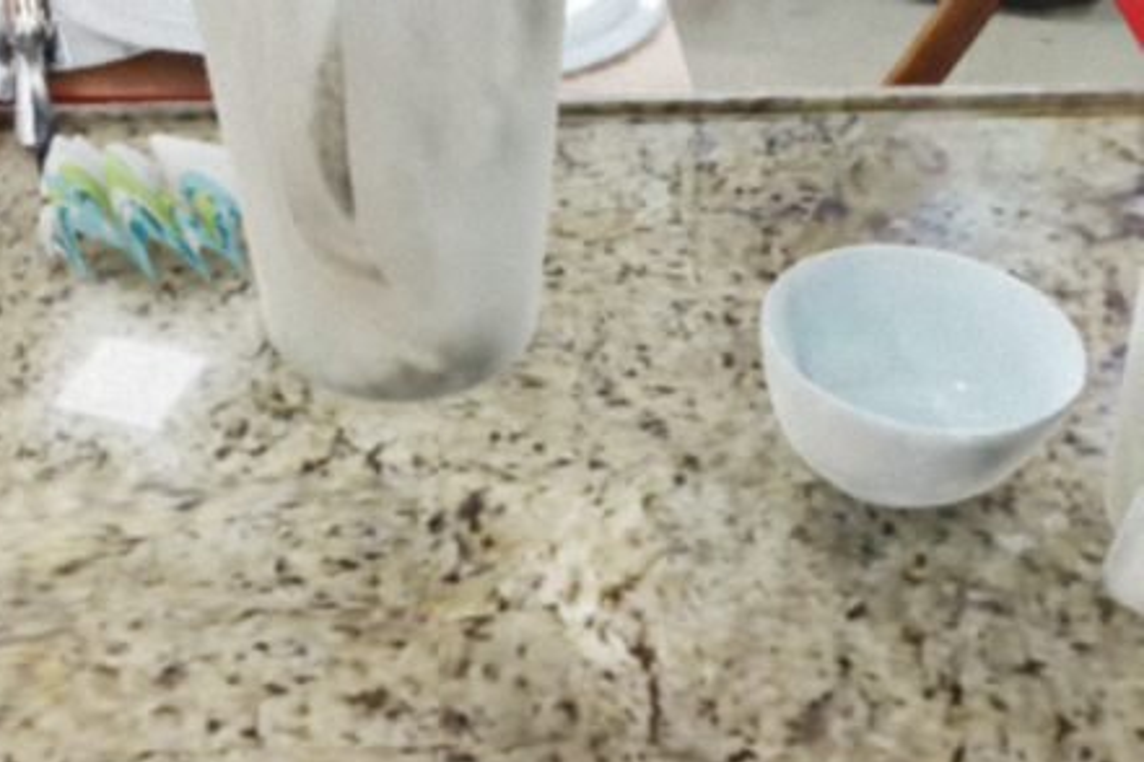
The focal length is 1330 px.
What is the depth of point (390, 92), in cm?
48.3
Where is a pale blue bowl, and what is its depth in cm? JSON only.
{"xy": [867, 353], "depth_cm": 59.4}
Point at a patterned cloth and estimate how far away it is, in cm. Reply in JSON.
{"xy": [123, 206], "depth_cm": 64.9}
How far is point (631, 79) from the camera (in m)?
0.830
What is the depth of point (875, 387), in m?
0.594
